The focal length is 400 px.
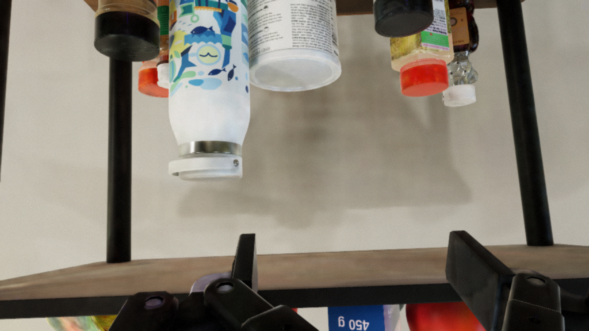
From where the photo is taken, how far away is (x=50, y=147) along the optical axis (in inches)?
26.35

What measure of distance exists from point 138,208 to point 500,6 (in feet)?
2.034

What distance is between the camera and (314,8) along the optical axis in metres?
0.394

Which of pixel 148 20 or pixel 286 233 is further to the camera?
pixel 286 233

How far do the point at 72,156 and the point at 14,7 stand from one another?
0.290m

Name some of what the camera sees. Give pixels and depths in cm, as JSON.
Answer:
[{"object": "white bottle", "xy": [207, 70], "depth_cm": 35.3}]

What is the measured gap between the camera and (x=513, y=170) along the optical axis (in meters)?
0.658

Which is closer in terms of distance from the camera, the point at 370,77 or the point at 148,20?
the point at 148,20

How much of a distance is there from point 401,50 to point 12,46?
0.658m

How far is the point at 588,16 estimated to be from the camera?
2.255 feet

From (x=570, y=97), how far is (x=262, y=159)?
20.86 inches

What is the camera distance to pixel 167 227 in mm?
653

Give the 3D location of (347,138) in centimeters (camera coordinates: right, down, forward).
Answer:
(8.9, -4.6, 66.7)

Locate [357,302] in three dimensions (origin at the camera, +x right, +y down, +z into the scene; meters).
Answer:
(0.038, 0.083, 0.241)

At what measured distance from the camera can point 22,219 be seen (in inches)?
25.84

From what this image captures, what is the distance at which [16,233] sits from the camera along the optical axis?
2.145ft

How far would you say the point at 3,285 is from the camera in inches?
12.56

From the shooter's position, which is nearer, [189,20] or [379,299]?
[379,299]
